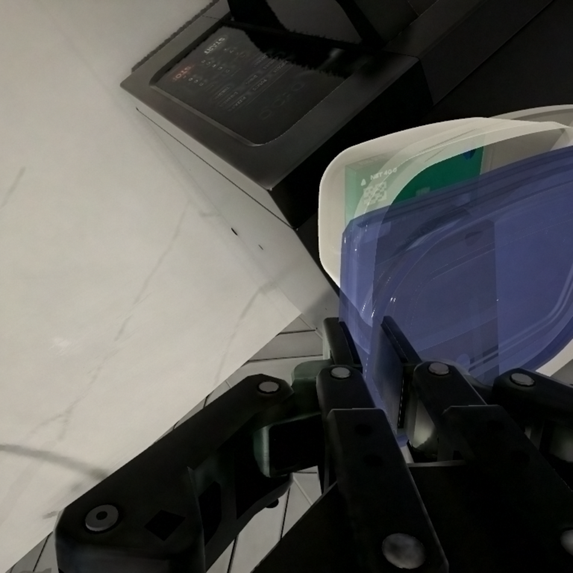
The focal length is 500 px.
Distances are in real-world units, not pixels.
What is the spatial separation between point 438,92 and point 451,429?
221mm

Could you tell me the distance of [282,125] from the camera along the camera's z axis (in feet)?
0.917

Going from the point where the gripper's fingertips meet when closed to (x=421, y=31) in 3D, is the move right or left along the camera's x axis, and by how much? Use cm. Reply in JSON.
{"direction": "right", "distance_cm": 4.9}

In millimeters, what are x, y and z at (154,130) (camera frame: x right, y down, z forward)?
(-131, -156, 494)

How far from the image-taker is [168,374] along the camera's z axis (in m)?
0.695

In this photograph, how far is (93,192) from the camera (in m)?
0.526

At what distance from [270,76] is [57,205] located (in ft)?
0.981

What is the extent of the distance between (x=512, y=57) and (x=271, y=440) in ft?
0.890

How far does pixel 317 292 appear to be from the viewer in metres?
0.380

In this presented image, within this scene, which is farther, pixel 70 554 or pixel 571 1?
pixel 571 1

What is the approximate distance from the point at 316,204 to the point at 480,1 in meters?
0.134

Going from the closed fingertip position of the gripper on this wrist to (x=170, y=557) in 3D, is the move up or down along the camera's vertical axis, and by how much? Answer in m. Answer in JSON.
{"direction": "down", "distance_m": 0.020}

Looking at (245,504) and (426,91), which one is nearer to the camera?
(245,504)

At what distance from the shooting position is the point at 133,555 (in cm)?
7.2

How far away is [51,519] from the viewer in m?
0.711

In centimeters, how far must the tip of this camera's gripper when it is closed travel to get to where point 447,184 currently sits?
15.8

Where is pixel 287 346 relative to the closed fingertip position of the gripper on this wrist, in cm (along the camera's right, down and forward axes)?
(-2.2, 7.1, 57.6)

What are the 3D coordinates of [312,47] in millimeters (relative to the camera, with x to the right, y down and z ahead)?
(17, -155, 322)

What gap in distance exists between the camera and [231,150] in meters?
0.284

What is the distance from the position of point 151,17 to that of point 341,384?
0.478 m

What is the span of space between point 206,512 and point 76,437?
641mm

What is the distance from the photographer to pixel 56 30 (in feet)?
1.451

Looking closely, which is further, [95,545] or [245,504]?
[245,504]

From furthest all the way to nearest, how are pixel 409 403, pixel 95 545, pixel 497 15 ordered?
pixel 497 15 > pixel 409 403 > pixel 95 545

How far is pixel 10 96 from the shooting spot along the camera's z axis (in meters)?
0.448

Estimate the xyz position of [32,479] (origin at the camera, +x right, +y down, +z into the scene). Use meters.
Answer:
(-0.338, 0.257, 0.661)

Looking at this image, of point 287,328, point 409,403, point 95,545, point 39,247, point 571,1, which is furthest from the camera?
point 287,328
